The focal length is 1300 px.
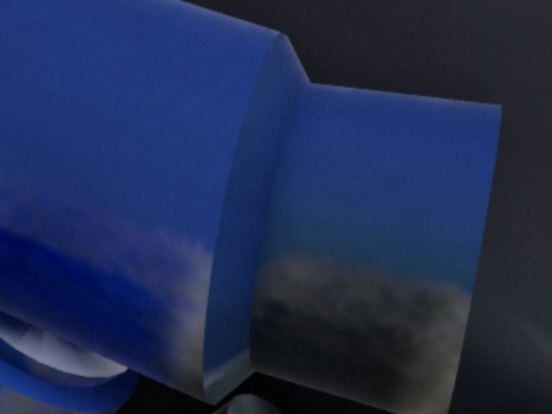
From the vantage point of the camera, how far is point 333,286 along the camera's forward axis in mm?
247

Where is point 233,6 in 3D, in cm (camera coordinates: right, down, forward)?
(-1.0, -4.7, 30.4)

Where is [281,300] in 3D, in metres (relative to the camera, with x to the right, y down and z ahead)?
(0.001, 0.018, 0.250)

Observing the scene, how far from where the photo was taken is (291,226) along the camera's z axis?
0.811 ft

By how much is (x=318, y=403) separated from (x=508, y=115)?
0.278 ft

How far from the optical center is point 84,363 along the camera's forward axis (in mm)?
284

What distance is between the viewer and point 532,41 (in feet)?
0.986

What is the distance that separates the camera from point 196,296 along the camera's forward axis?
0.798ft

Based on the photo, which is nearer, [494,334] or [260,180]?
[260,180]

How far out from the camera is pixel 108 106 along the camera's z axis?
0.243 metres

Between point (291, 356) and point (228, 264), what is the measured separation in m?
0.027

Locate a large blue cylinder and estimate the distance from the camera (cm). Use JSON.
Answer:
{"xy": [257, 191], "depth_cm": 24.6}

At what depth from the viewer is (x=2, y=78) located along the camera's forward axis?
0.245 m

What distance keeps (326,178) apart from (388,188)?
0.47 inches

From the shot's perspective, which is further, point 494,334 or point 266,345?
point 494,334

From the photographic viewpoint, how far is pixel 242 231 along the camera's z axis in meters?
0.244

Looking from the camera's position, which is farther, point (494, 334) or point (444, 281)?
point (494, 334)

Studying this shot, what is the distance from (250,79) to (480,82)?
0.247 ft
